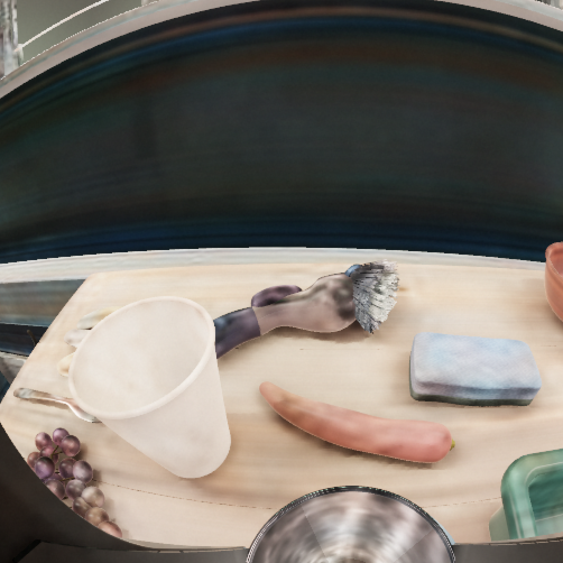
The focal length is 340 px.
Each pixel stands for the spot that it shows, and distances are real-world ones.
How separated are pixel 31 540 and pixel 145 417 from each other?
13.3cm

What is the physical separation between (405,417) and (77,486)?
0.263 m

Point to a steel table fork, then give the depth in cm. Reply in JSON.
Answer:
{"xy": [17, 393], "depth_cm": 29.4}

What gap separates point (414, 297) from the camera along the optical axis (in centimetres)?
35.4

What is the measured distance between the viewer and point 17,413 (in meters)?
0.276

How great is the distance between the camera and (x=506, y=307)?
323 millimetres

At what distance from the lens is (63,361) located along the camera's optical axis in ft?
1.009

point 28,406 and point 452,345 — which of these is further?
point 28,406

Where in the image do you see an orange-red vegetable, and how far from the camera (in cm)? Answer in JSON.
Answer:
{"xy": [384, 436], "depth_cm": 20.2}

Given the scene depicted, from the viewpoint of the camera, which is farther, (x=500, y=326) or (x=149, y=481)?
(x=500, y=326)

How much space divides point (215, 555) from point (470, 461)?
211 mm

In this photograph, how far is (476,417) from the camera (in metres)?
0.223

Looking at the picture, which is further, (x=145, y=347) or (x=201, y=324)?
(x=145, y=347)

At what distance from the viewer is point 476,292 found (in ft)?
1.152

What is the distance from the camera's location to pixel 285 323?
320 millimetres

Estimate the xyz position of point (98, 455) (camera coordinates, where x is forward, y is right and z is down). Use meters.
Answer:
(0.234, -0.161, 0.138)

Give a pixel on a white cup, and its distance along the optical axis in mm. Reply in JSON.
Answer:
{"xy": [174, 367], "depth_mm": 236}

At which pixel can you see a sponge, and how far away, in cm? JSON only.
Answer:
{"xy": [497, 374], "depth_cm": 22.4}

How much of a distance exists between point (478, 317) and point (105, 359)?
343mm

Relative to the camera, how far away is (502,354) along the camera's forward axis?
0.239m

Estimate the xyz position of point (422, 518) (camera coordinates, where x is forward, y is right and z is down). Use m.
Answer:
(0.086, 0.044, 0.078)
